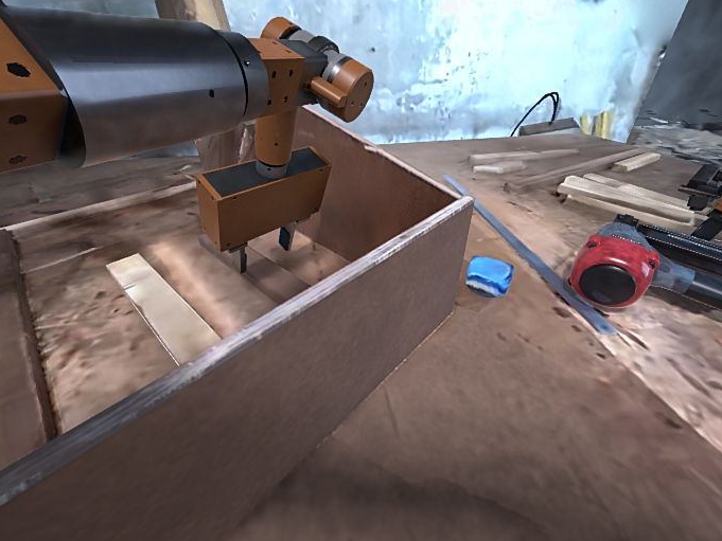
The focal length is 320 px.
Question: Determine whether the point at (421, 317) is positioned farther from the camera than the long metal ruler located at (522, 249).
Answer: No

Question: which one is more distant the blue tape measure located at (494, 274) or the light wooden slat located at (194, 338)
Answer: The blue tape measure

Question: From the light wooden slat located at (194, 338), how far is the long wooden stick located at (538, 181), in inches?
Answer: 33.7 inches

Question: How far off is the long wooden stick located at (538, 181) from whoever took this picture, in inches?
Answer: 32.2 inches

Question: Which of these two is further from the camera: the point at (81, 536), the point at (21, 34)?
Answer: The point at (81, 536)

